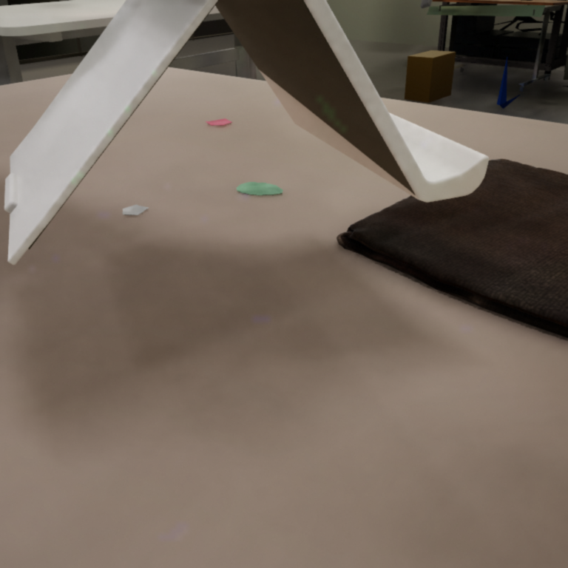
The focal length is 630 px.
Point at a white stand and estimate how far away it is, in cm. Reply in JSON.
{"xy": [305, 49], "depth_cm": 18.7}
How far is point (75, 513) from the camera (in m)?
0.168
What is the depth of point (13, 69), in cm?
154.8
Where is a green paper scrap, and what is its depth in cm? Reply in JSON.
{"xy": [273, 189], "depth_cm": 38.8}
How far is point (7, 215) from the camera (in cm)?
36.2
